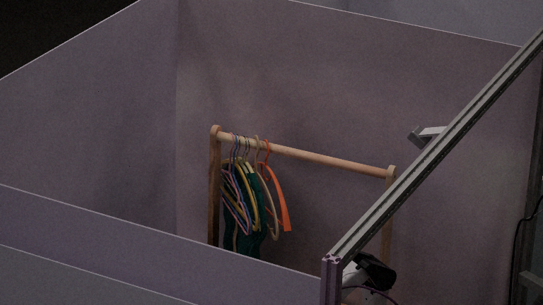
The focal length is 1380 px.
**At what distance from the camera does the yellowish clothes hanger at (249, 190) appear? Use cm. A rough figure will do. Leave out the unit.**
375

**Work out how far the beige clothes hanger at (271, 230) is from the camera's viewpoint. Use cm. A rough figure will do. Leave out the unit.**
373

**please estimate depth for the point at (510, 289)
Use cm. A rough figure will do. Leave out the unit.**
375

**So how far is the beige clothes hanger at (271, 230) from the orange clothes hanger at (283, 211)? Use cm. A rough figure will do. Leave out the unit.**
7

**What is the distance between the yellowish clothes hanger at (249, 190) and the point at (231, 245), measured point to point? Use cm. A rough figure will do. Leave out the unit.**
31

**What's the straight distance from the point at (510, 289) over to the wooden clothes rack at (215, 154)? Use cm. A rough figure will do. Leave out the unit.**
89

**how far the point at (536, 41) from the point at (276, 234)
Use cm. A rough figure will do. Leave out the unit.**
86

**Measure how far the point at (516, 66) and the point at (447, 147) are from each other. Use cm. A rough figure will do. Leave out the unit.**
46

